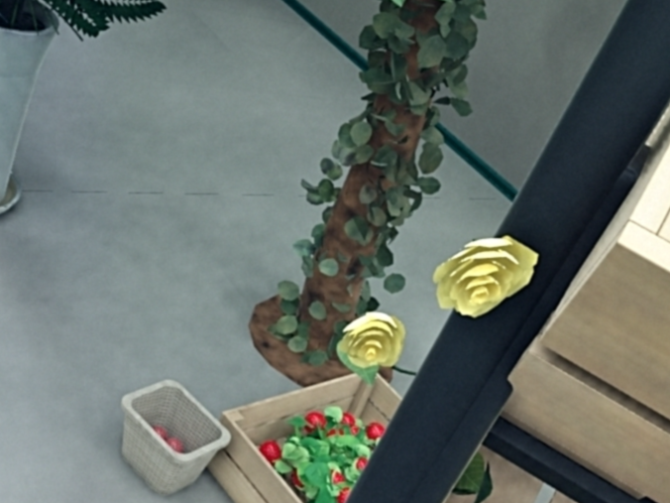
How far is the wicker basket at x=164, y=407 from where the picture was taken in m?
The distance from the camera to the wicker basket at x=164, y=407 is 1.87 m.
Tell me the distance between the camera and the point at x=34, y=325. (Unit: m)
The point at x=34, y=325 appears at a camera distance of 2.05 m.
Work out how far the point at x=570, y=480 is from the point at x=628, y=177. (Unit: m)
Measured point to point, the point at x=570, y=480 and the point at x=628, y=177 are 0.12 m apart.
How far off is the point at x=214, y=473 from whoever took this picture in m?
The picture puts the point at x=214, y=473 at a depth of 1.87 m.
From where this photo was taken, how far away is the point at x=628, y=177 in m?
The camera's distance to the point at x=628, y=177 comes out to 0.29 m.
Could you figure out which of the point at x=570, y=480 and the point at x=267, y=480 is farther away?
From the camera's viewpoint, the farther of the point at x=570, y=480 and the point at x=267, y=480 is the point at x=267, y=480.
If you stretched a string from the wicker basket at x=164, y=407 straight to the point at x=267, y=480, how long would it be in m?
The point at x=267, y=480 lies at a distance from the wicker basket at x=164, y=407 of about 0.27 m.
